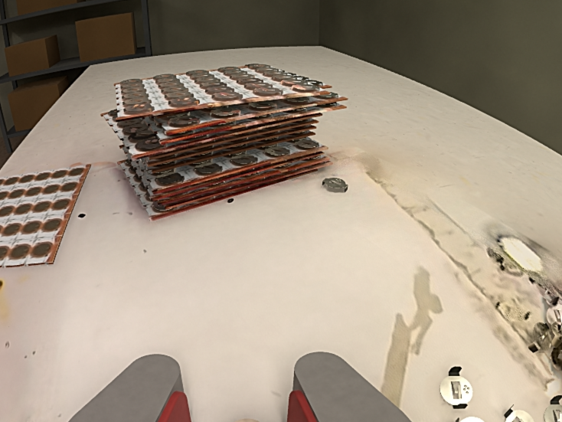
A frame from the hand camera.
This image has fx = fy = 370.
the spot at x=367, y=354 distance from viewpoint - 167 mm
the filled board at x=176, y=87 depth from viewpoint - 262 mm
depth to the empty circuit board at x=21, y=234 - 227 mm
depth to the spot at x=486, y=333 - 174 mm
